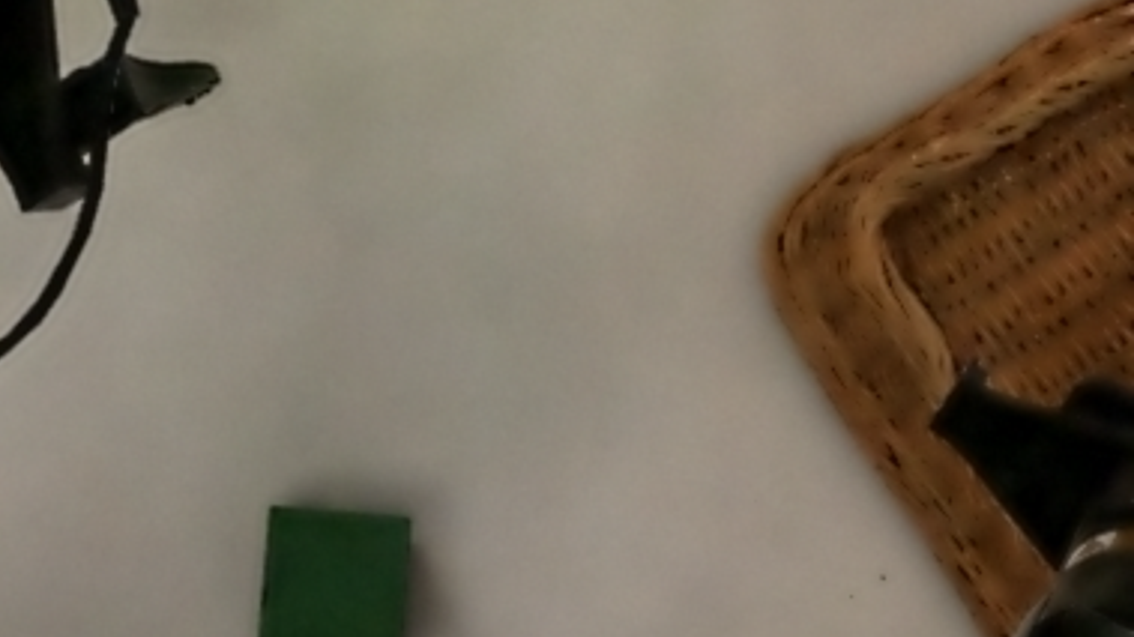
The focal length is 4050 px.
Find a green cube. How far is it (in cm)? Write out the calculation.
Location: (321, 569)
Endpoints: (263, 581), (406, 593)
Apparent span = sqrt((406 - 263)**2 + (593 - 581)**2) = 144 px
Actual span ~ 4.9 cm
Depth = focal length * actual span / apparent span = 4050 * 4.9 / 144 = 137.8 cm
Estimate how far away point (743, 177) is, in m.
1.47
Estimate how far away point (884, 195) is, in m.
1.40
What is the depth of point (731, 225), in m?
1.47
